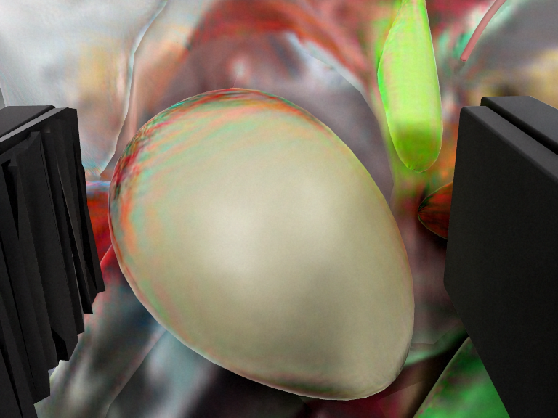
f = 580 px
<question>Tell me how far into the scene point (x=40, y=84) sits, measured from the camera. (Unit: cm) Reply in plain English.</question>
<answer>The camera sees point (x=40, y=84) at a depth of 14.6 cm.</answer>
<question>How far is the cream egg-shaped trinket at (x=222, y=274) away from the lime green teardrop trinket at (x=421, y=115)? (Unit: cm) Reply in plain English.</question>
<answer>Straight-line distance, the cream egg-shaped trinket at (x=222, y=274) to the lime green teardrop trinket at (x=421, y=115): 4.6 cm.</answer>
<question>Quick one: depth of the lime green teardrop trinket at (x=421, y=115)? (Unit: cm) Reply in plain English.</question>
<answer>Relative to the camera, the lime green teardrop trinket at (x=421, y=115) sits at a depth of 10.0 cm.</answer>
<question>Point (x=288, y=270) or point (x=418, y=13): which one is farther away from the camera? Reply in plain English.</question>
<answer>In terms of distance to the camera, between point (x=288, y=270) and point (x=418, y=13) the larger belongs to point (x=418, y=13).</answer>
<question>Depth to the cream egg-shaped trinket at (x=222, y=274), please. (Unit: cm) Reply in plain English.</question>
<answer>From the lens, the cream egg-shaped trinket at (x=222, y=274) is about 7.7 cm away.</answer>
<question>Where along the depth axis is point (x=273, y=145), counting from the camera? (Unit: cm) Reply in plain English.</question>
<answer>Along the camera's viewing axis, point (x=273, y=145) is 8.3 cm out.</answer>
